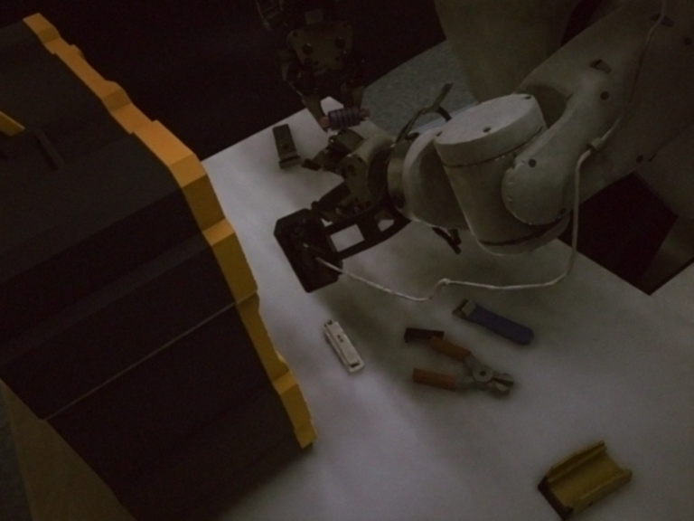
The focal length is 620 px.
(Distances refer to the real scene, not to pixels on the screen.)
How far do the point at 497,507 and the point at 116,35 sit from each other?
1.656 metres

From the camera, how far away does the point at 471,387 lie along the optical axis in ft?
1.860

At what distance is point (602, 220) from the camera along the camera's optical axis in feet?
3.452

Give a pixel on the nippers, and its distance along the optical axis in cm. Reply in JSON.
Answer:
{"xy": [493, 380], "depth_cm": 56.4}

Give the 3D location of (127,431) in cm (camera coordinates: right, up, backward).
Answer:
(-14.5, -11.3, -41.4)

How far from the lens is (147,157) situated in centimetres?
36.0

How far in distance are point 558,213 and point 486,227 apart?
0.052 m

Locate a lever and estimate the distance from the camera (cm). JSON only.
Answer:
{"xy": [509, 330], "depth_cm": 60.0}

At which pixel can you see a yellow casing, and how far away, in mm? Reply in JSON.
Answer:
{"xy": [568, 478], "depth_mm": 491}

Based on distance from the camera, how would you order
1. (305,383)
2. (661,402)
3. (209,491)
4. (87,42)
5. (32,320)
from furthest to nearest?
(87,42), (305,383), (661,402), (209,491), (32,320)

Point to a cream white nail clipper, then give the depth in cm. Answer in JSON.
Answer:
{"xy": [347, 352], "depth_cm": 61.4}

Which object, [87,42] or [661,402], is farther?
[87,42]

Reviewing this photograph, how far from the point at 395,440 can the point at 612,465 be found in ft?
0.578

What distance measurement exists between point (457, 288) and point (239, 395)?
0.292 metres

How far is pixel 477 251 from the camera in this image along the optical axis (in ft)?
2.292

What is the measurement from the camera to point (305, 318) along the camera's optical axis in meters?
0.674

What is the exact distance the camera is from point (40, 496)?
1.967 feet

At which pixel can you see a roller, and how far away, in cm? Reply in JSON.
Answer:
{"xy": [335, 118], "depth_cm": 68.9}

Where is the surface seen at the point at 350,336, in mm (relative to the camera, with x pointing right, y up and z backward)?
(3, -79, -643)

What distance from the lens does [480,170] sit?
0.423 m

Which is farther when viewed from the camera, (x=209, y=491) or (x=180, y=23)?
(x=180, y=23)

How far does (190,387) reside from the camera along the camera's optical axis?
427 mm
